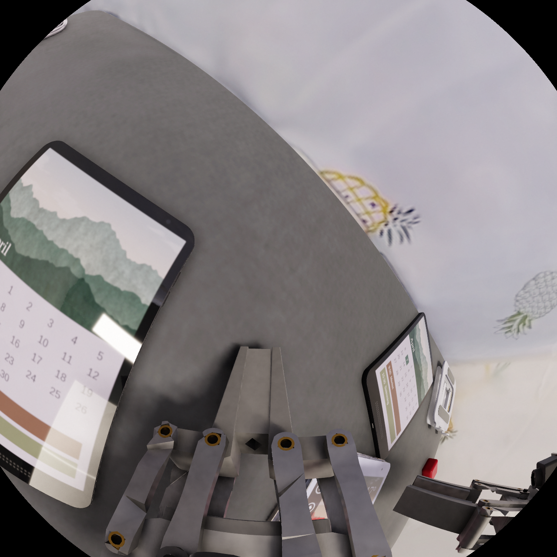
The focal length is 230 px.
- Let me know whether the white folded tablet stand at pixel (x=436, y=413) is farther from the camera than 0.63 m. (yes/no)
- No
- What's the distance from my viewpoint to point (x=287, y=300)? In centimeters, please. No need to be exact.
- 17 cm
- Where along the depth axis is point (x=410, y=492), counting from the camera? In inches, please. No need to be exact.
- 4 in
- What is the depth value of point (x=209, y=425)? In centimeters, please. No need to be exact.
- 12 cm
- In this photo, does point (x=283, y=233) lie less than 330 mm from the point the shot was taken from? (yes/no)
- Yes
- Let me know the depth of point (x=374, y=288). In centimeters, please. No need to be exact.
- 24 cm
